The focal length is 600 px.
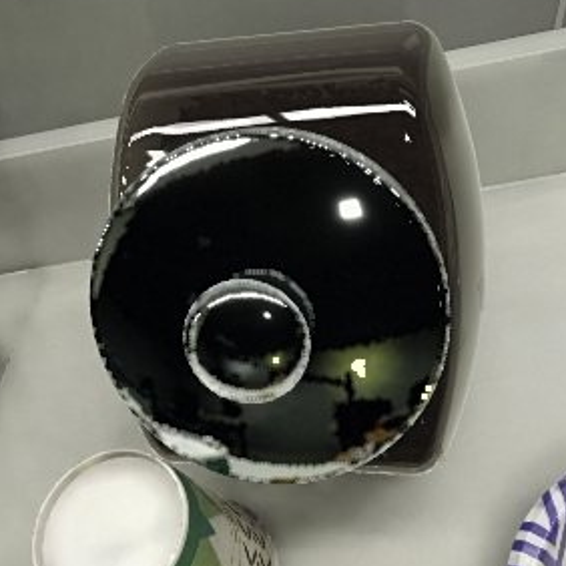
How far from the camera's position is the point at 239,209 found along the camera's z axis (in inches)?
7.64

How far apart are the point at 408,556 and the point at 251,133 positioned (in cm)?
22.5

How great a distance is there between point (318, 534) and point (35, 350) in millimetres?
235

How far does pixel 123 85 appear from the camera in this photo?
1.206ft

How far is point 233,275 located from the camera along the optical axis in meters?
0.20

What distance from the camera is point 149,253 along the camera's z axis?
20.4 cm

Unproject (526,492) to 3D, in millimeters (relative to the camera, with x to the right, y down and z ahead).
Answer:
(127, 109, 306)

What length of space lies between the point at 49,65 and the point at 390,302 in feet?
0.87

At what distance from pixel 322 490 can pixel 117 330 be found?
16.8cm

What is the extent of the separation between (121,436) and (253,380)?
0.704ft

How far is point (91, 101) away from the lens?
0.37 meters

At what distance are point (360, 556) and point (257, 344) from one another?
179mm

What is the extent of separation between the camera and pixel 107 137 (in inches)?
14.78

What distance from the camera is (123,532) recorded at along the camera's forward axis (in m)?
0.22

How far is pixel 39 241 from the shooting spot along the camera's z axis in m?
0.44

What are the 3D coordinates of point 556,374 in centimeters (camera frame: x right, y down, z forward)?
(15.7, 5.3, 34.2)

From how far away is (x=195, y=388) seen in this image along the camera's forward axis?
0.690 ft

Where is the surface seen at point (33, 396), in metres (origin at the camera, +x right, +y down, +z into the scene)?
(-0.165, 0.076, 0.395)
